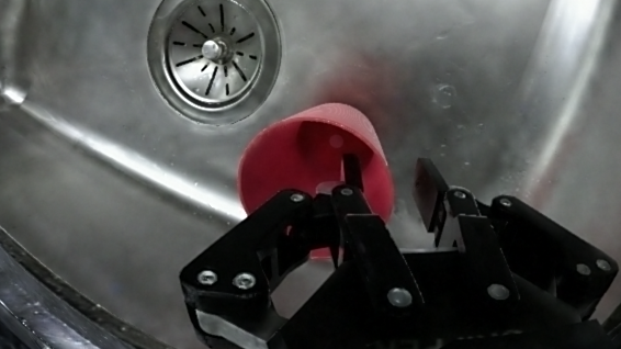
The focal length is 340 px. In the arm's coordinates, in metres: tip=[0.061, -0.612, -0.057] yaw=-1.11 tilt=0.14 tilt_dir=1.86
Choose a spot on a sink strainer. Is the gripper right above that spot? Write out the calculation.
Sink strainer: at (216, 46)
Where the gripper would land: (383, 164)
Error right in the picture ≈ -0.126 m
Error up in the picture ≈ 0.054 m
Picture right, in the arm's axes = (cos(yaw), sin(yaw)) = (cos(-1.11), sin(-1.11)) = (0.445, -0.896)
Picture up, in the arm's axes = (-sin(yaw), cos(yaw)) = (0.896, 0.445)
Move = error right * picture right + error up * picture up = -0.126 * (0.445, -0.896) + 0.054 * (0.896, 0.445) = (-0.008, 0.137) m
Target = tip + move = (0.061, -0.612) + (-0.008, 0.137) = (0.053, -0.475) m
Length of the move = sqrt((-0.008)^2 + 0.137^2) = 0.137 m
Lined up (within 0.02 m)? 0.137 >= 0.02, so no
